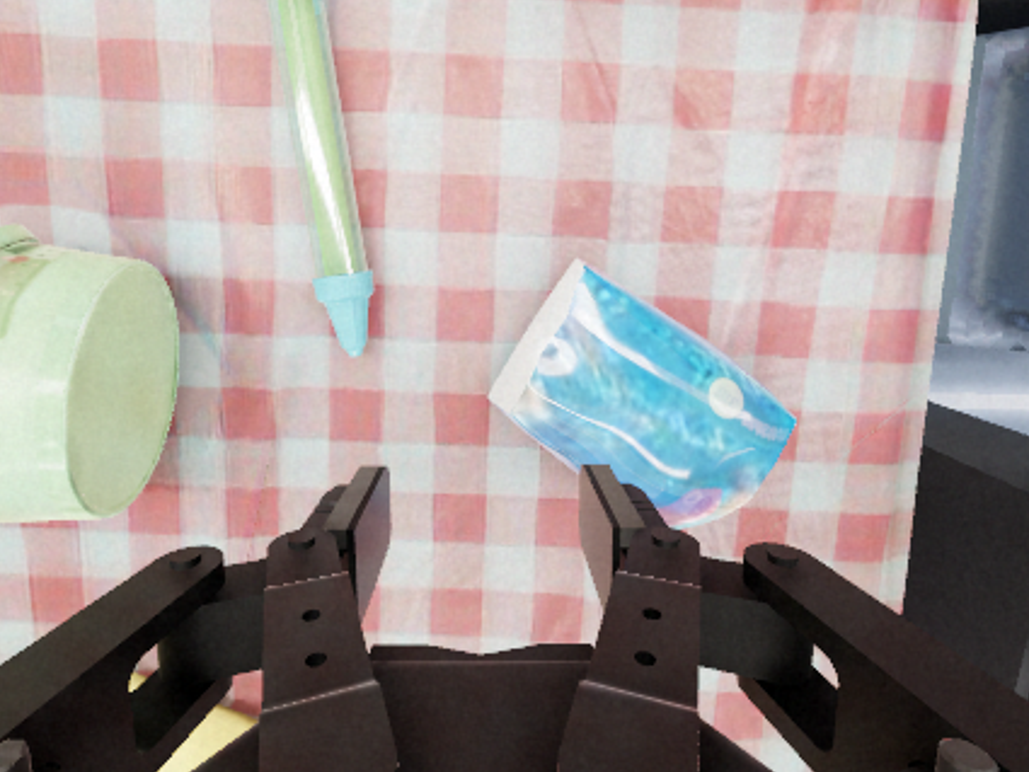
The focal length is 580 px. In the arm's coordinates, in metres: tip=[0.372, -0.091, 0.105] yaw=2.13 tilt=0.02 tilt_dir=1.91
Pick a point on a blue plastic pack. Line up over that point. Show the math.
Blue plastic pack: at (579, 383)
Spot straight below the gripper: (481, 360)
Offset right in the image ≈ 0.045 m
Offset up in the image ≈ 0.001 m
Image right, in the arm's axes = (cos(yaw), sin(yaw)) = (cos(2.13), sin(2.13)) = (-0.531, 0.848)
Image up, in the arm's axes = (-sin(yaw), cos(yaw)) = (-0.848, -0.531)
Move = offset right × image right + offset up × image up = 0.045 × (-0.531, 0.848) + 0.001 × (-0.848, -0.531) = (-0.025, 0.038) m
Target = tip + move = (0.372, -0.091) + (-0.025, 0.038) = (0.347, -0.053) m
Distance to move = √((-0.025)² + 0.038²) = 0.045 m
Lined up before the move (within 0.02 m)? 0.045 ≥ 0.02, so no
